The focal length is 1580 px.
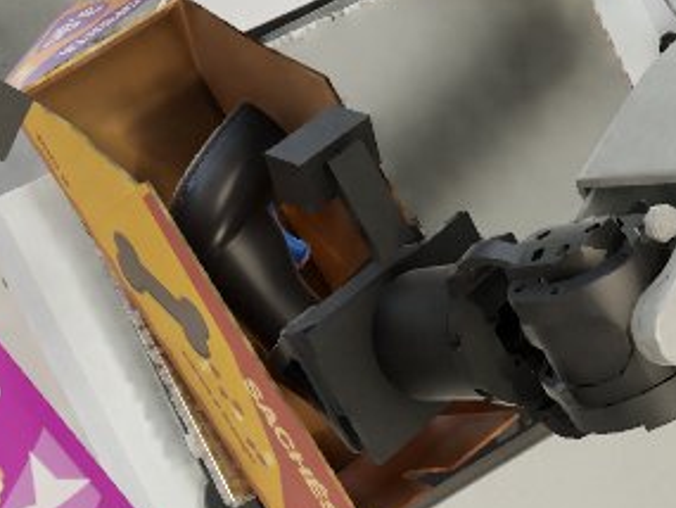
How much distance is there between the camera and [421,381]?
65.4 centimetres

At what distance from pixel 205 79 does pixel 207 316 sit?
0.184m

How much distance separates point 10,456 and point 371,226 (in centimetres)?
17.9

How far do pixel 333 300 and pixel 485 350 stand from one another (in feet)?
0.306

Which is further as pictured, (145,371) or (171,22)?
(145,371)

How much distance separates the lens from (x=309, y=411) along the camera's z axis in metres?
0.878

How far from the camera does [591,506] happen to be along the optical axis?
80.33 inches

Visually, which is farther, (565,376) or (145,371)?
(145,371)

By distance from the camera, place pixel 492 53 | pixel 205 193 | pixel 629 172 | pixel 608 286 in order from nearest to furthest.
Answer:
pixel 608 286
pixel 629 172
pixel 205 193
pixel 492 53

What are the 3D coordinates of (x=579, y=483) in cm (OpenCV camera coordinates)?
(31.3, 29.6, 203.9)

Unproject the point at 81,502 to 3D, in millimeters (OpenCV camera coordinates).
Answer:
(-98, 95, 599)

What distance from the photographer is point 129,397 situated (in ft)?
3.165

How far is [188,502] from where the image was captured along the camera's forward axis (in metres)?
0.969

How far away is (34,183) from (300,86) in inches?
9.86

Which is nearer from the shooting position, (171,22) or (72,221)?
(171,22)

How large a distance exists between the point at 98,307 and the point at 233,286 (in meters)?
0.221

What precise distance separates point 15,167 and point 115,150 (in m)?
1.017

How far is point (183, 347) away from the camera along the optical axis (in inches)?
32.21

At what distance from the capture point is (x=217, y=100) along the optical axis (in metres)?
0.883

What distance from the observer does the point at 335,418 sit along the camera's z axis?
69.3cm

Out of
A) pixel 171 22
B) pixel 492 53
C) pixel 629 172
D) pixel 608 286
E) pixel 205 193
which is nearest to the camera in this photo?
pixel 608 286

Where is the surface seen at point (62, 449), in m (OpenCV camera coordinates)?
(-0.104, 0.074, 0.593)

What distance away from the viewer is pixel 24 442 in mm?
580
